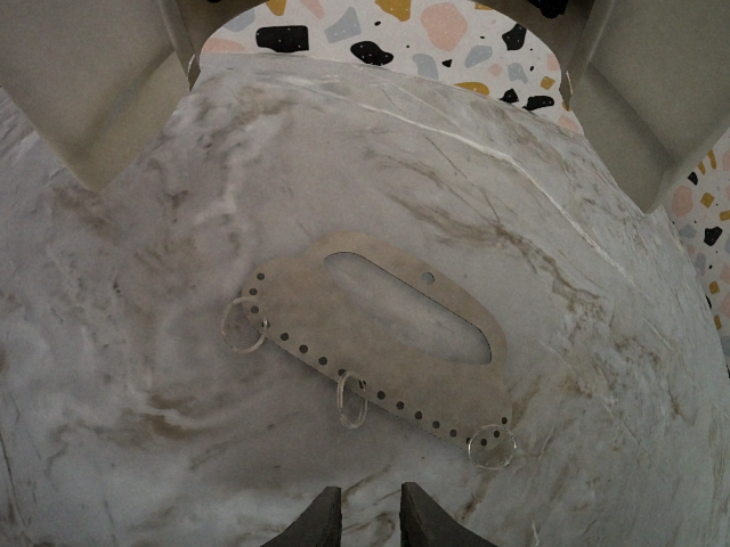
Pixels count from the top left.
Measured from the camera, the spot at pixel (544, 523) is five inches away.
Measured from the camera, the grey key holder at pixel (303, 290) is six inches away.
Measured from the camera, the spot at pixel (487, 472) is five inches away.
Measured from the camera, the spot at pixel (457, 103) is eleven inches away.
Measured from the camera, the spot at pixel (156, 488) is four inches away.
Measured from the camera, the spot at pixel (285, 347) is five inches away.
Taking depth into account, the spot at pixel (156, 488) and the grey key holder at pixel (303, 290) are four inches apart.
